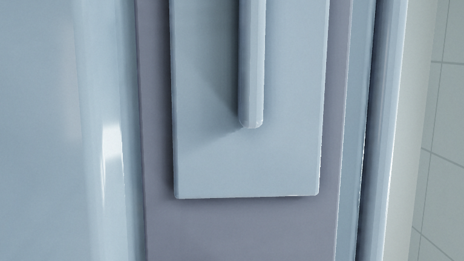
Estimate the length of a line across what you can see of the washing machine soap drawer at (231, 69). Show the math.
Physical span ≈ 4.9 cm
Endpoints: (170, 69), (325, 69)
Apparent span = 325 − 170 = 155 px
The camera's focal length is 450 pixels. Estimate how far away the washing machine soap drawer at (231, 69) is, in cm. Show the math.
Distance from the camera = focal length × physical span ÷ apparent span = 450 × 4.9 ÷ 155 = 14.2 cm
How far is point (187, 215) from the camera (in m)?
0.155
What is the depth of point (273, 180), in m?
0.150
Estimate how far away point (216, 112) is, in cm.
14.3
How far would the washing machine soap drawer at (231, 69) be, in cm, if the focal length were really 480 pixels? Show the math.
Distance from the camera = focal length × physical span ÷ apparent span = 480 × 4.9 ÷ 155 = 15.2 cm
